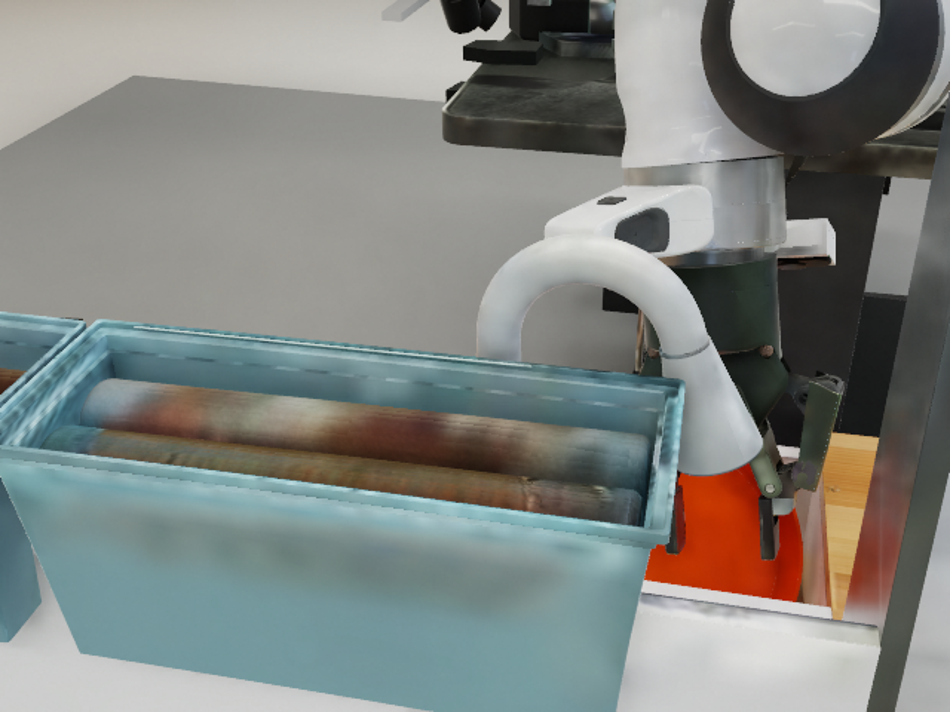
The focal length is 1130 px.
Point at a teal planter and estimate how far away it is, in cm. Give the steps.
Position in the image: (440, 465)
Opposite edges: (4, 485), (649, 555)
Apparent size = sqrt((649 - 4)**2 + (555 - 485)**2) = 649 px
True size ~ 24.8 cm
Depth = focal length * true size / apparent size = 1130 * 24.8 / 649 = 43.2 cm
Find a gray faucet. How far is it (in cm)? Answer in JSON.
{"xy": [624, 266], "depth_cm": 44.4}
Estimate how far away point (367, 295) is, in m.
2.097
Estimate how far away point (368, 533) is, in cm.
41.0
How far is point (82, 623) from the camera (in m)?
0.479
